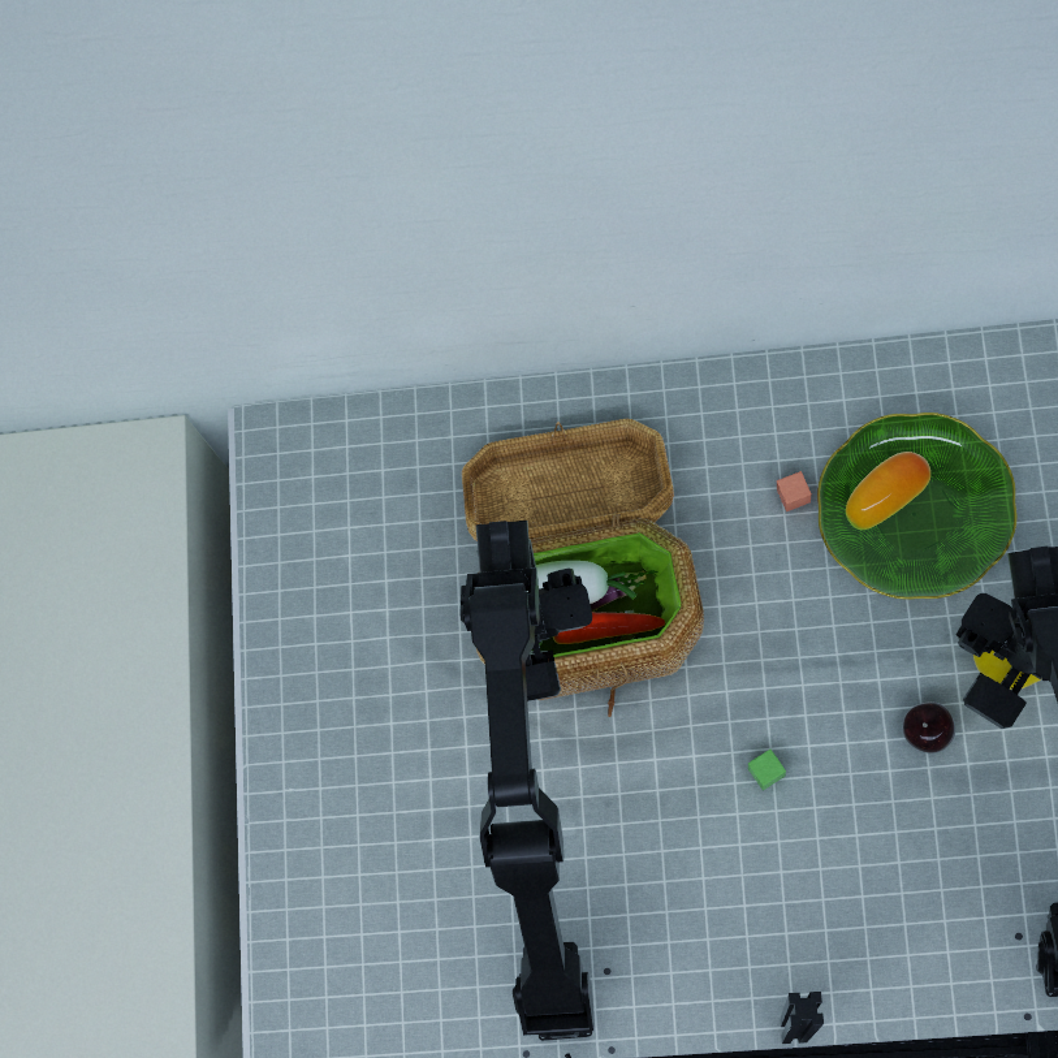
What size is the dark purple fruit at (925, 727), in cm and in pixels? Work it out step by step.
Physical size ≈ 6.3 cm
Endpoints: (901, 727), (955, 727)
Apparent size = 955 - 901 = 54 px
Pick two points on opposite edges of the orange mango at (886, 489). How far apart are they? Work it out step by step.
Physical size ≈ 12.1 cm
Endpoints: (848, 520), (925, 458)
Apparent size = √((925 - 848)² + (520 - 458)²) = 99 px
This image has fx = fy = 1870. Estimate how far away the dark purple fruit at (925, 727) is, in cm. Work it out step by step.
Distance from the camera = focal length · physical size / apparent size = 1870 · 6.3 / 54 = 218.2 cm
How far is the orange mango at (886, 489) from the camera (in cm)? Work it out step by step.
Distance from the camera = focal length · physical size / apparent size = 1870 · 12.1 / 99 = 228.6 cm
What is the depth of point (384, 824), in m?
2.373
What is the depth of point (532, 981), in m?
2.128
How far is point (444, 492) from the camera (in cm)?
247.4
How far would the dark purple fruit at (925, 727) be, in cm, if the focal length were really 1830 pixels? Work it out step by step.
Distance from the camera = focal length · physical size / apparent size = 1830 · 6.3 / 54 = 213.5 cm
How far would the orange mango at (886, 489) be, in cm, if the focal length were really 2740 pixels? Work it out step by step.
Distance from the camera = focal length · physical size / apparent size = 2740 · 12.1 / 99 = 334.9 cm
